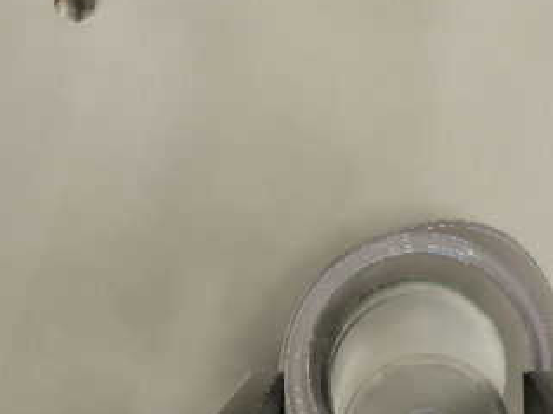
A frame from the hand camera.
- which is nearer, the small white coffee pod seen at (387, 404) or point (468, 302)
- the small white coffee pod seen at (387, 404)
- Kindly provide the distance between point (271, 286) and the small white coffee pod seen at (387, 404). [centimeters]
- 7.1 centimetres
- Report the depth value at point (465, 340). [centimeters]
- 16.1 centimetres
